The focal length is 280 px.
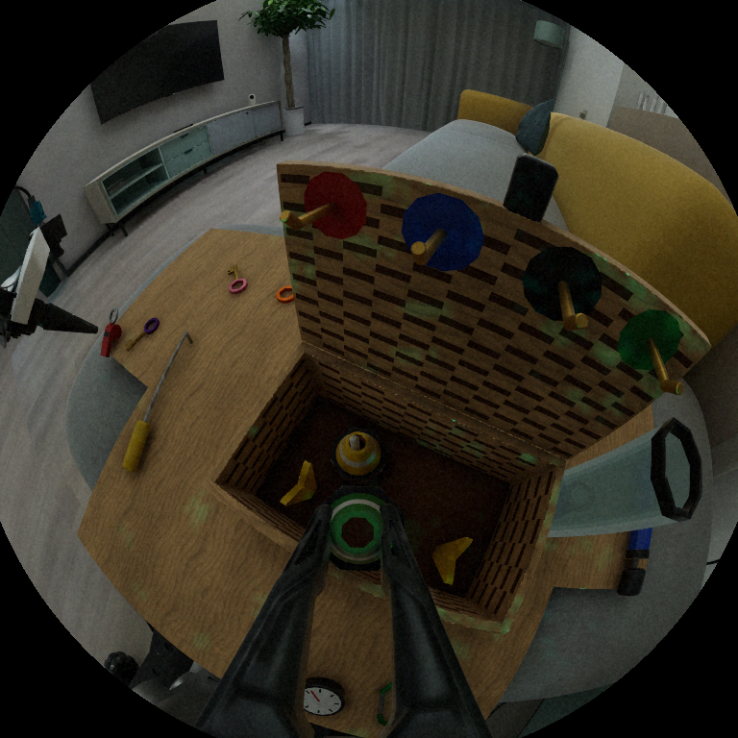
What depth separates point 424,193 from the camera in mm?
68

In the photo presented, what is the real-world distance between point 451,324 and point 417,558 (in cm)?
14.5

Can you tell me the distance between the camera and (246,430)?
13.0 centimetres

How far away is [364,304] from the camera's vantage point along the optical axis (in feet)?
0.374

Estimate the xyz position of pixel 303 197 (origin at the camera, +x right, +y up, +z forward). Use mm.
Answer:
(-24, 63, 86)

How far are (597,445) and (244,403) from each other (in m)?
0.312

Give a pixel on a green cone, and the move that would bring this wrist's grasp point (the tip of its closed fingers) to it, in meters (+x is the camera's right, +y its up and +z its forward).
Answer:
[359, 505], offset (0.001, 0.005, -0.004)

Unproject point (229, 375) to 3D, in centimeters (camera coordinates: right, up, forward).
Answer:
(-12.1, -0.5, 21.7)

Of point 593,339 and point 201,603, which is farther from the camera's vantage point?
point 201,603

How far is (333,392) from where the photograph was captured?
18.4 centimetres

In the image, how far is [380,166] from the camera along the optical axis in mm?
1483

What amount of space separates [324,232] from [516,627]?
0.267m

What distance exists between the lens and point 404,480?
172mm

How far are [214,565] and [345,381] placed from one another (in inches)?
6.44

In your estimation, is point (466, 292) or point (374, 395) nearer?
point (466, 292)

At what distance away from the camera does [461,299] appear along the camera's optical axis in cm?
9.0

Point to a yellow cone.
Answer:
(353, 466)

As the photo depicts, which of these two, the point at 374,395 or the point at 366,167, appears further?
the point at 374,395

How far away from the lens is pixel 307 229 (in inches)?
3.81
